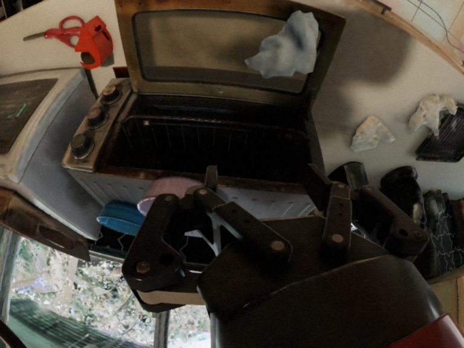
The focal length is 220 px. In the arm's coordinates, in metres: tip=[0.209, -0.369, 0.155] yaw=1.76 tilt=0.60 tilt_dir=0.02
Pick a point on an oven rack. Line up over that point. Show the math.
Oven rack: at (302, 134)
Spot straight below the gripper: (255, 46)
Error right in the image ≈ 0.085 m
Error up in the image ≈ -0.097 m
Image right, in the arm's axes = (cos(yaw), sin(yaw)) = (cos(1.76), sin(1.76)) = (-0.188, 0.982)
Image up, in the arm's axes = (-sin(yaw), cos(yaw)) = (-0.982, -0.188)
Move = error right × image right + error up × image up = 0.085 × (-0.188, 0.982) + (-0.097) × (-0.982, -0.188) = (0.079, 0.102) m
Target = tip + move = (0.209, -0.369) + (0.079, 0.102) = (0.288, -0.267) m
Distance to move = √(0.079² + 0.102²) = 0.129 m
Lined up to begin with (within 0.02 m)? 0.129 ≥ 0.02, so no
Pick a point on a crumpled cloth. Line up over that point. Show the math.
Crumpled cloth: at (292, 47)
Spot straight below the gripper: (255, 46)
Error right in the image ≈ 0.051 m
Error up in the image ≈ 0.017 m
Image right, in the arm's axes = (cos(yaw), sin(yaw)) = (cos(1.76), sin(1.76)) = (-0.188, 0.982)
Image up, in the arm's axes = (-sin(yaw), cos(yaw)) = (-0.982, -0.188)
Move = error right × image right + error up × image up = 0.051 × (-0.188, 0.982) + 0.017 × (-0.982, -0.188) = (-0.026, 0.047) m
Target = tip + move = (0.209, -0.369) + (-0.026, 0.047) = (0.183, -0.322) m
Distance to move = √((-0.026)² + 0.047²) = 0.054 m
Lined up to begin with (within 0.02 m)? 0.054 ≥ 0.02, so no
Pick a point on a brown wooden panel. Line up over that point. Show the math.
Brown wooden panel: at (32, 218)
Spot straight below the gripper: (255, 46)
Error right in the image ≈ -0.416 m
Error up in the image ≈ -0.166 m
Image right, in the arm's axes = (cos(yaw), sin(yaw)) = (cos(1.76), sin(1.76)) = (-0.188, 0.982)
Image up, in the arm's axes = (-sin(yaw), cos(yaw)) = (-0.982, -0.188)
Move = error right × image right + error up × image up = -0.416 × (-0.188, 0.982) + (-0.166) × (-0.982, -0.188) = (0.241, -0.377) m
Target = tip + move = (0.209, -0.369) + (0.241, -0.377) = (0.450, -0.746) m
Distance to move = √(0.241² + (-0.377)²) = 0.447 m
Lined up to begin with (within 0.02 m)? 0.447 ≥ 0.02, so no
